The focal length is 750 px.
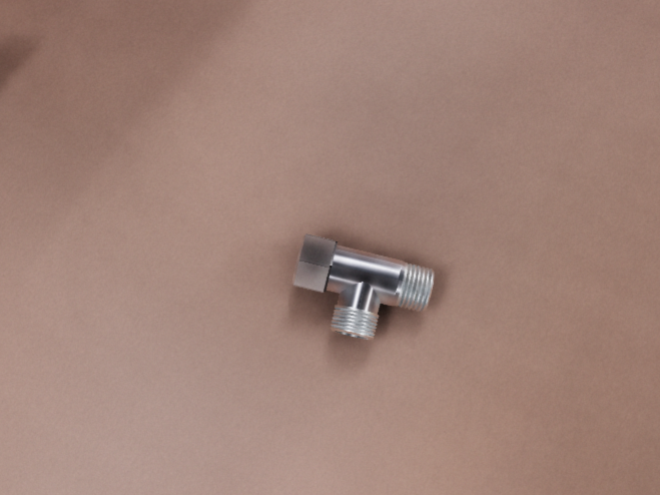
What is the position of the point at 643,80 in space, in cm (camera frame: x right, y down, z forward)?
(14.9, -7.9, 35.9)

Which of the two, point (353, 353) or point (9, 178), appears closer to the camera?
point (353, 353)

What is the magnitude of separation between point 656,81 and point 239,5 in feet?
0.67

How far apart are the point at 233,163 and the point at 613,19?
19.8cm

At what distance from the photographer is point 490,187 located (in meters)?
0.35

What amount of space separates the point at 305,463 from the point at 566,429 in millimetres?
110

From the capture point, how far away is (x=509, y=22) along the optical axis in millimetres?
368

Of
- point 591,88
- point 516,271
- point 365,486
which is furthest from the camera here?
point 591,88

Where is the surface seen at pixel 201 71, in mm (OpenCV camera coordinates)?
(-63, -86, 364)

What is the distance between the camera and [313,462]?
317 millimetres

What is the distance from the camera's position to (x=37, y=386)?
0.33m

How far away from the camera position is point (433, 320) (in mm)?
331

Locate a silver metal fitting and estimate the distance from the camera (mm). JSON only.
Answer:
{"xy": [380, 275], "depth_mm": 315}

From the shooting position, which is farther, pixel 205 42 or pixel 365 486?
pixel 205 42

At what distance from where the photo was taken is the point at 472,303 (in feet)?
1.09

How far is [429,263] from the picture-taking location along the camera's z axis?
1.108 ft

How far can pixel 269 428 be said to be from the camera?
320mm

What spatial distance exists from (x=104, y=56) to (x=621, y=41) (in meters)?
0.25
